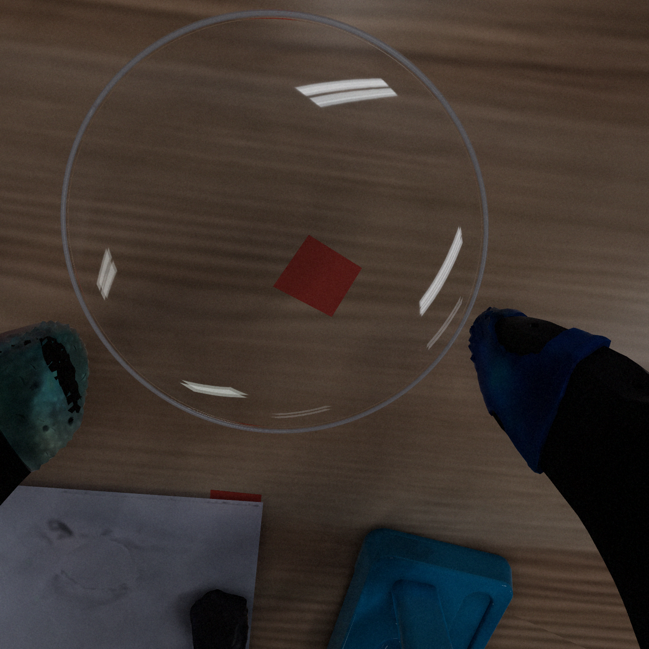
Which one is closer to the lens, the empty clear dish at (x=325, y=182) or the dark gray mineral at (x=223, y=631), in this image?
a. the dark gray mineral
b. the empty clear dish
b. the empty clear dish
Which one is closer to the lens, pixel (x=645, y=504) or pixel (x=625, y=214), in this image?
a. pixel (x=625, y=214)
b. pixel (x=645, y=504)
b. pixel (x=645, y=504)
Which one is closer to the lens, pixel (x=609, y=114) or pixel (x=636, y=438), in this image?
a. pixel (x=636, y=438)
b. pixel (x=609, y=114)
a. pixel (x=636, y=438)
